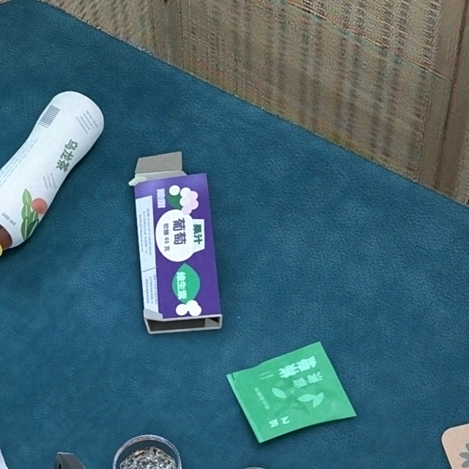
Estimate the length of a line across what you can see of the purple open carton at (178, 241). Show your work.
Actual span ~ 7.5 cm
Edge pixels: (139, 246), (213, 238)
Span in the image = sqrt((213 - 139)**2 + (246 - 238)**2) = 74 px
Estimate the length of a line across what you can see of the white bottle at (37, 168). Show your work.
Actual span ~ 5.6 cm
Edge pixels: (15, 153), (60, 184)
Span in the image = sqrt((60 - 15)**2 + (184 - 153)**2) = 55 px
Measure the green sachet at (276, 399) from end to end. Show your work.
Actual span ~ 9.5 cm
Edge pixels: (244, 412), (337, 378)
Span in the image = sqrt((337 - 244)**2 + (412 - 378)**2) = 99 px
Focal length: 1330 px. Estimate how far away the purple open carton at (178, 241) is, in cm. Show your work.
Distance = focal length * actual span / span in the image = 1330 * 7.5 / 74 = 134.8 cm
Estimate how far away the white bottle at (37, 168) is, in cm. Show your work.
Distance = focal length * actual span / span in the image = 1330 * 5.6 / 55 = 135.4 cm
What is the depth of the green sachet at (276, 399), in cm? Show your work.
Distance = focal length * actual span / span in the image = 1330 * 9.5 / 99 = 127.6 cm
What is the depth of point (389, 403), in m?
1.23
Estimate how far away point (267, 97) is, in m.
1.95
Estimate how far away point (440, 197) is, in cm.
138.5
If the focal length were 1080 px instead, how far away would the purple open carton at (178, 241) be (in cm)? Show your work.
Distance = focal length * actual span / span in the image = 1080 * 7.5 / 74 = 109.5 cm
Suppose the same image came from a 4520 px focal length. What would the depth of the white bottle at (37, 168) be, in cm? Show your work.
Distance = focal length * actual span / span in the image = 4520 * 5.6 / 55 = 460.2 cm
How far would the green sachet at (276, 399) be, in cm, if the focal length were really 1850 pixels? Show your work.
Distance = focal length * actual span / span in the image = 1850 * 9.5 / 99 = 177.5 cm
